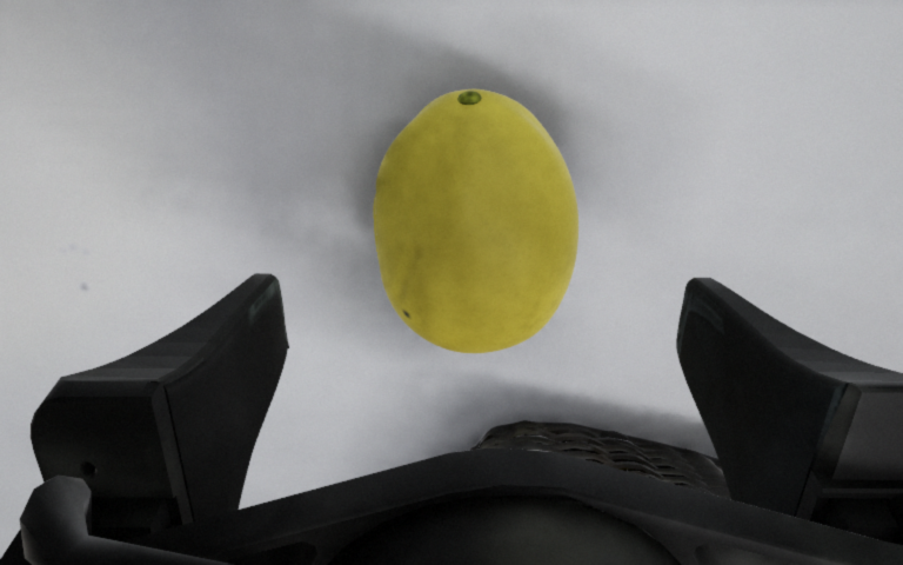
> what in-plane offset gets the end effector aligned with the spot at (871, 10) in the wrist cam view
A rough figure will do.
12 cm right, 6 cm up
> How far must I push the gripper forward so the fingertips line up with the lemon? A rough figure will do.
Roughly 2 cm
> How far vertically does the spot at (294, 170) sit from the gripper's forward line, in the gripper's own frame? A rough figure will do.
1 cm up
> In the wrist view, how should the gripper be shifted to sit in line with the spot at (476, 164)? A rough figure will do.
0 cm left, 3 cm up
> Looking down from my wrist, is the spot at (294, 170) off to my left? Yes or no?
Yes
